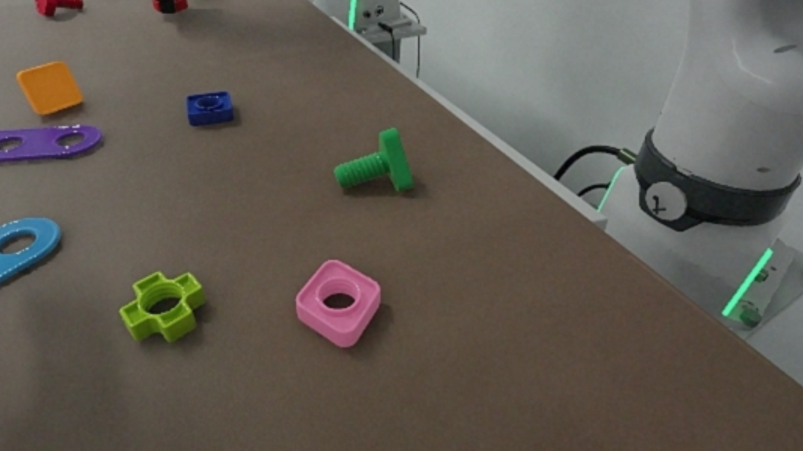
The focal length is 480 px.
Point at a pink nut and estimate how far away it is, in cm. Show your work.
Position in the image: (337, 325)
Edges: (308, 281), (368, 321)
Size in pixels = √((368 − 308)² + (321 − 281)²) = 72 px
Physical size ≈ 4.5 cm
Depth = focal length × physical size ÷ size in pixels = 480 × 4.5 ÷ 72 = 30.0 cm
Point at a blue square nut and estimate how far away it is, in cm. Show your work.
Position in the image: (220, 113)
Edges: (186, 111), (232, 105)
Size in pixels = √((232 − 186)² + (111 − 105)²) = 46 px
Physical size ≈ 4.4 cm
Depth = focal length × physical size ÷ size in pixels = 480 × 4.4 ÷ 46 = 45.9 cm
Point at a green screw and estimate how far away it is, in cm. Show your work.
Position in the image: (367, 170)
Edges: (336, 178), (405, 157)
Size in pixels = √((405 − 336)² + (178 − 157)²) = 72 px
Physical size ≈ 5.8 cm
Depth = focal length × physical size ÷ size in pixels = 480 × 5.8 ÷ 72 = 38.7 cm
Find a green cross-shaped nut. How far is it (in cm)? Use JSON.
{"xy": [169, 323], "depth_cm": 26.7}
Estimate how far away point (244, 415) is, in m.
0.24
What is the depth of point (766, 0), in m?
0.34
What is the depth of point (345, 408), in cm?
24.6
